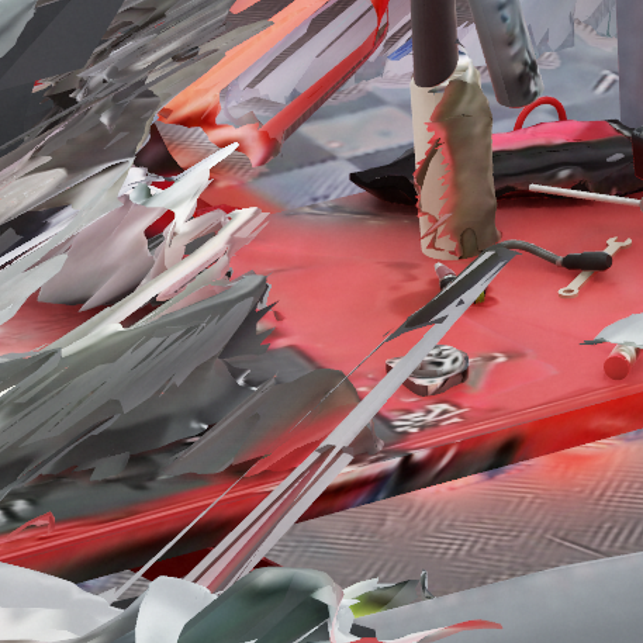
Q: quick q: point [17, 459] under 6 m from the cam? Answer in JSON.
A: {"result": true}
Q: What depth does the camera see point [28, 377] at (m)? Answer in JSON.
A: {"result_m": 3.57}
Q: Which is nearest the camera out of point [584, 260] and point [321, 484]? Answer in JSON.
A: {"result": "point [321, 484]"}
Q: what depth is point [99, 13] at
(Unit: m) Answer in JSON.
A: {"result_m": 3.49}
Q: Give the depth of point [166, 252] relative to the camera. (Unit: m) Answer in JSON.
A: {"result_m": 3.85}
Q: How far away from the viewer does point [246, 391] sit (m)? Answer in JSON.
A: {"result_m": 3.74}
